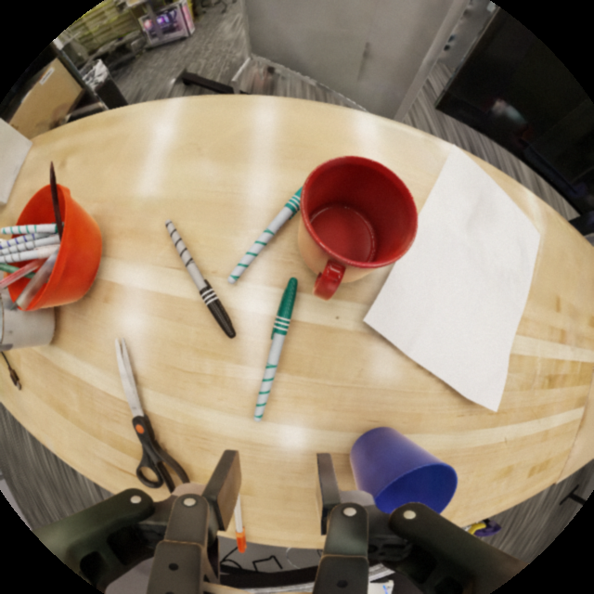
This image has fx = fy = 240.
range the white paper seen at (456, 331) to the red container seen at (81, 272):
0.403 m
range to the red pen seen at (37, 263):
0.163 m
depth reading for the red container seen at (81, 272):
0.183 m
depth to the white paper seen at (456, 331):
0.224 m
